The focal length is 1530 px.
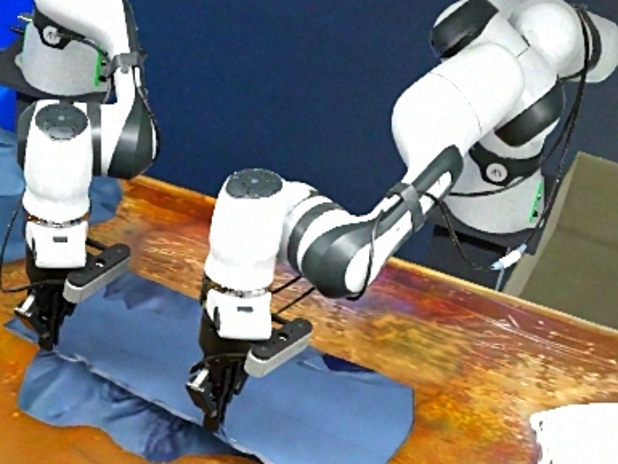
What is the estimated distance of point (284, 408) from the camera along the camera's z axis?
2143 mm

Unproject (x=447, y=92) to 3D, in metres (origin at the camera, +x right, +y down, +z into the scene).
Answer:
(0.175, -0.177, 1.981)

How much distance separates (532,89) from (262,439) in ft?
1.949

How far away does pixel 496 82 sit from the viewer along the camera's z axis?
200.0 centimetres

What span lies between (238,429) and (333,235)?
348mm

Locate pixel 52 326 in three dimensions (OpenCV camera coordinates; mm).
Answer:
(-355, 131, 2104)

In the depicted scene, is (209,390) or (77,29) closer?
(209,390)

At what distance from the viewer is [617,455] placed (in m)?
2.167

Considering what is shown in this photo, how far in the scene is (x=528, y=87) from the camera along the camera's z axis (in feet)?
6.884

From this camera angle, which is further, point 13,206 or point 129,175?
point 13,206

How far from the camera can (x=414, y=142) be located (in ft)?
6.401

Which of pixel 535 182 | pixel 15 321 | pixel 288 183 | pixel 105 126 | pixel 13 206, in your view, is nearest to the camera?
pixel 288 183

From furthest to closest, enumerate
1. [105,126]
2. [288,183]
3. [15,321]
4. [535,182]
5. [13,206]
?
[535,182] → [13,206] → [15,321] → [105,126] → [288,183]

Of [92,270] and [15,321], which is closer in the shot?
[92,270]

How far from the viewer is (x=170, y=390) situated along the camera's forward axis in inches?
82.71

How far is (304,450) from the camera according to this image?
2.053m

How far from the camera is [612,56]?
7.873ft

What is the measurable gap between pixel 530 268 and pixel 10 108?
1.394m

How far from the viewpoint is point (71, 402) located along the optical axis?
2.101 metres

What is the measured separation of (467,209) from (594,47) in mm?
366

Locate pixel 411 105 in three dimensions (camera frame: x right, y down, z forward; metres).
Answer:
(0.131, -0.161, 1.982)

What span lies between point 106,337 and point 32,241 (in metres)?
0.275

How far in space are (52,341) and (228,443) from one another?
0.997 feet
